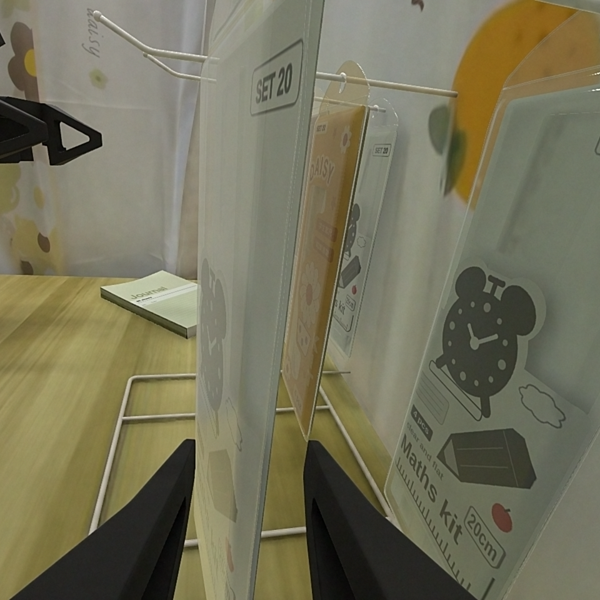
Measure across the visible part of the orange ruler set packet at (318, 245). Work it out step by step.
Physical span ≈ 23.3 cm
Endpoints: (290, 401), (353, 60)
Apparent span = √((353 - 290)² + (401 - 60)²) = 347 px
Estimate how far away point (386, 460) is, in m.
0.315
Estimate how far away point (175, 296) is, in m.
0.580
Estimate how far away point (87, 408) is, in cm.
34.7
